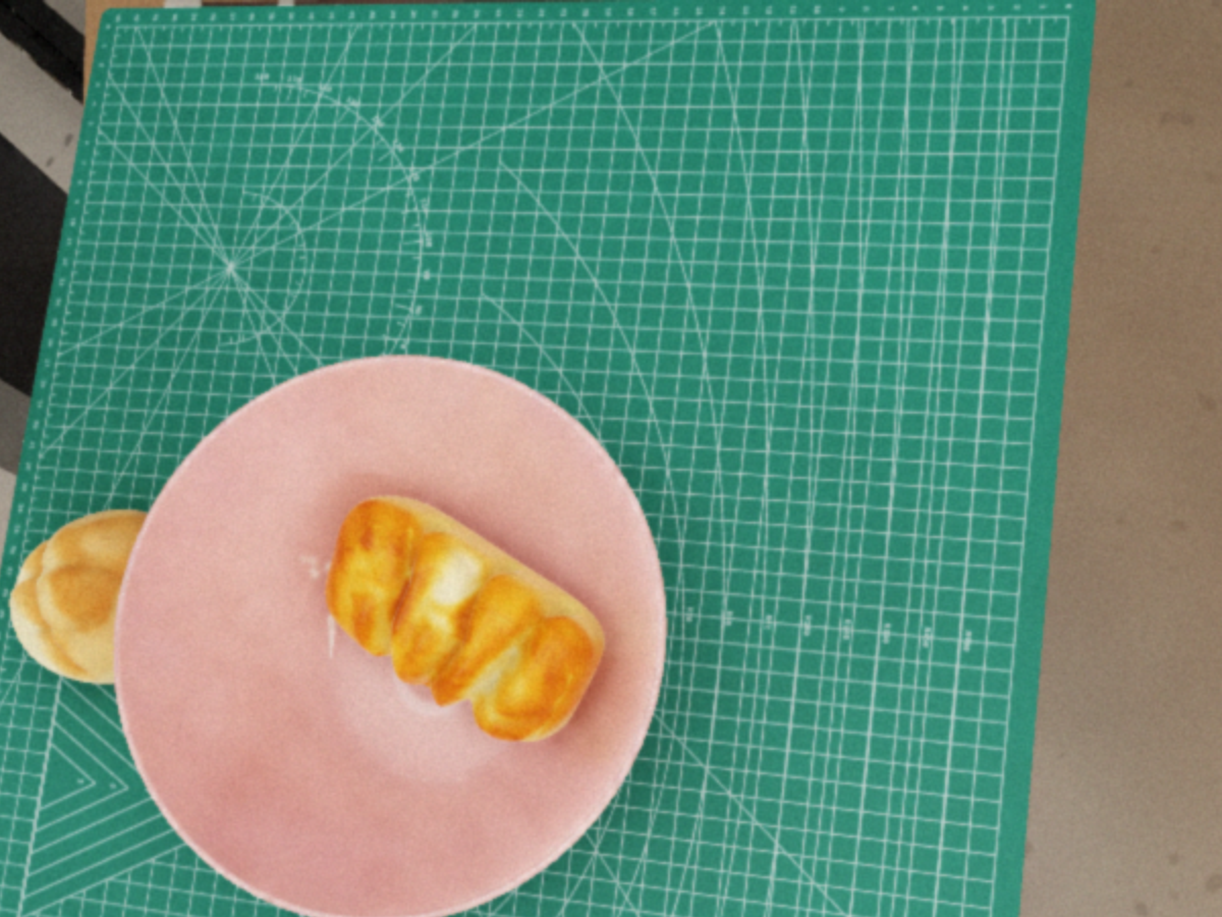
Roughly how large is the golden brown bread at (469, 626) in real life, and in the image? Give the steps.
True size ≈ 11.4 cm
Edges: (336, 540), (580, 699)
Size in pixels = √((580 - 336)² + (699 - 540)²) = 291 px
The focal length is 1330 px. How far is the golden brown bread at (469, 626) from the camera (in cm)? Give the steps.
Depth = focal length × true size / size in pixels = 1330 × 11.4 / 291 = 52.1 cm
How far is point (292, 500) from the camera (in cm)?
53.7
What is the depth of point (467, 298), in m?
0.581
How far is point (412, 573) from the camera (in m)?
0.504
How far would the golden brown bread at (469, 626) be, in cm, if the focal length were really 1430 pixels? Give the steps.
Depth = focal length × true size / size in pixels = 1430 × 11.4 / 291 = 56.0 cm
